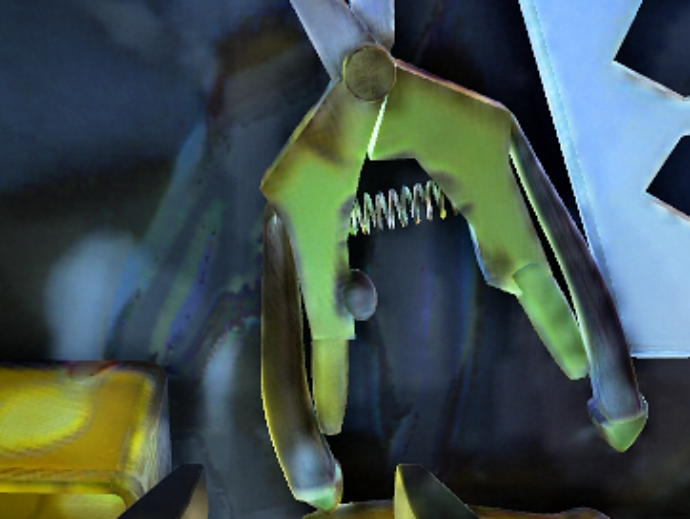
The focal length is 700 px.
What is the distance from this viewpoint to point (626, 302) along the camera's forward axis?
0.156 metres

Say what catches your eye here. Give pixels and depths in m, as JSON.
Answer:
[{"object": "green snips", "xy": [355, 121], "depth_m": 0.135}]

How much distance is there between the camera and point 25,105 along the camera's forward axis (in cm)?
14.4

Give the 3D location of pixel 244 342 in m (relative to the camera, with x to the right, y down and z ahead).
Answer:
(-0.025, 0.020, 0.171)

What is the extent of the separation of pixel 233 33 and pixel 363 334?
0.248 ft

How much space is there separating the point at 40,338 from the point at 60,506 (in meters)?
0.053

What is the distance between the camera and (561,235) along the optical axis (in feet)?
0.483

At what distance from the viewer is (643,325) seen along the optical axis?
0.516 ft

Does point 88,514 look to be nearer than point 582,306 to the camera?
No

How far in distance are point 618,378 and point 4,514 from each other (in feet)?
0.540

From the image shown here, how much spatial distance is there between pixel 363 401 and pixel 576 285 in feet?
0.199

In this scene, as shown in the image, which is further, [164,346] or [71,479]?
[164,346]

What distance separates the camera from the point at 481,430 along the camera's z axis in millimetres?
185

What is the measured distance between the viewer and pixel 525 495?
7.68 inches

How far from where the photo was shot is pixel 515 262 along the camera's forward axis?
0.489 feet

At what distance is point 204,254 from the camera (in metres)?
0.160

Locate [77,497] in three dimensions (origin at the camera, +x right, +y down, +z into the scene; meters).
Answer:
(-0.073, 0.065, 0.188)

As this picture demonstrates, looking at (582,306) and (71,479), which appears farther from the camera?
(582,306)
